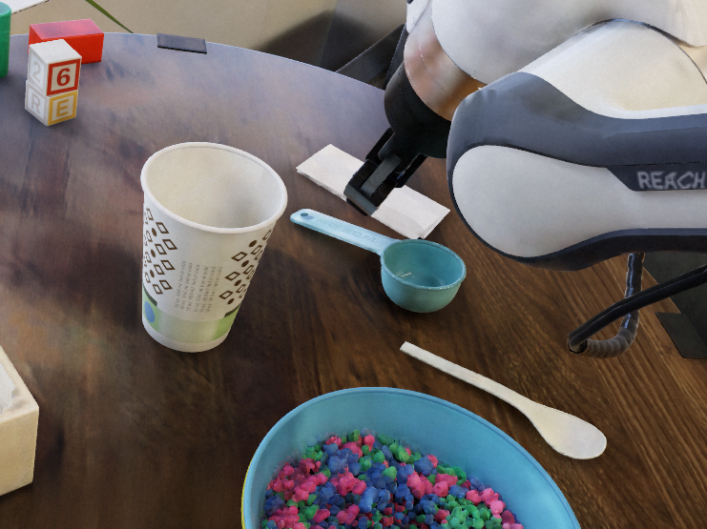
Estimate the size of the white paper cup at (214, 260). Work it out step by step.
Actual span ≈ 13.1 cm
Opposite edges: (213, 143), (215, 346)
Apparent span = √((215 − 213)² + (346 − 143)²) = 203 px
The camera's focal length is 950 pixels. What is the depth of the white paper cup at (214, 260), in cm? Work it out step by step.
Depth = focal length × actual span / apparent span = 950 × 13.1 / 203 = 61.3 cm
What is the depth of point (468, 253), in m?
0.765
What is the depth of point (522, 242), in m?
0.450
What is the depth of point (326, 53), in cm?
234.7
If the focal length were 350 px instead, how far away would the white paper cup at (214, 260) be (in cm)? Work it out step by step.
Depth = focal length × actual span / apparent span = 350 × 13.1 / 203 = 22.6 cm
